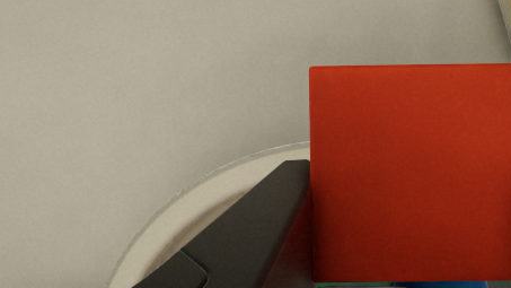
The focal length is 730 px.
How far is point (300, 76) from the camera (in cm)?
24.8
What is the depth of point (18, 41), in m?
0.258
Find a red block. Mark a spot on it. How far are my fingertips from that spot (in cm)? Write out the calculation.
Where the fingertips would meet: at (394, 188), depth ≈ 11.2 cm
Red block: at (450, 131), depth ≈ 9.8 cm
Ahead = object depth - fingertip depth = 9.8 - 11.2 = -1.4 cm
Right of the fingertips ≈ 0.7 cm
Down from the fingertips ≈ -1.0 cm
Straight-line distance = √(ahead² + right² + down²) = √((-1.4)² + 0.7² + (-1.0)²) = 1.9 cm
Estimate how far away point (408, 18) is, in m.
0.240
